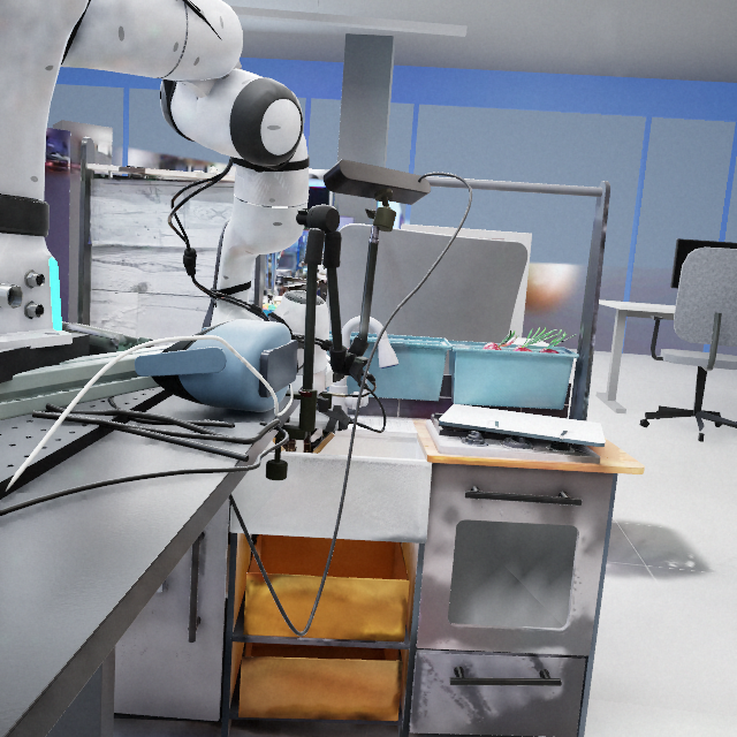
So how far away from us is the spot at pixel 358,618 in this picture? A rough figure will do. 4 ft
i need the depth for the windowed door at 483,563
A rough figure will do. 4 ft
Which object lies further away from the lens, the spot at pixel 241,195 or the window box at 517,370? the window box at 517,370
